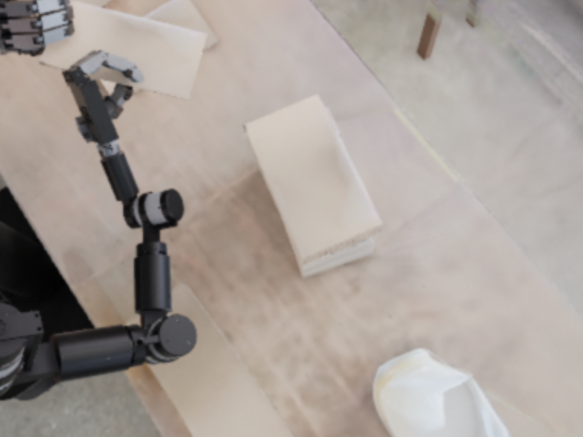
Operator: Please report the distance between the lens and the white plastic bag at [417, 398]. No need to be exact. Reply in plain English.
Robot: Seen from the camera, the white plastic bag at [417, 398] lies at a depth of 5 ft.
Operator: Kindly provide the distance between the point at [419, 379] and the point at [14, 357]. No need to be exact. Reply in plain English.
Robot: The estimated distance from the point at [14, 357] to the point at [419, 379] is 3 ft.
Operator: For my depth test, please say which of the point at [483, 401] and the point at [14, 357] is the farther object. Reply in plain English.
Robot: Of the point at [483, 401] and the point at [14, 357], the more distant from the viewpoint is the point at [483, 401].
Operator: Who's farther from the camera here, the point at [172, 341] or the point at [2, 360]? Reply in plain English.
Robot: Measured from the camera, the farther of the point at [172, 341] and the point at [2, 360] is the point at [172, 341].
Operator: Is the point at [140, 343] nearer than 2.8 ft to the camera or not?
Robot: nope
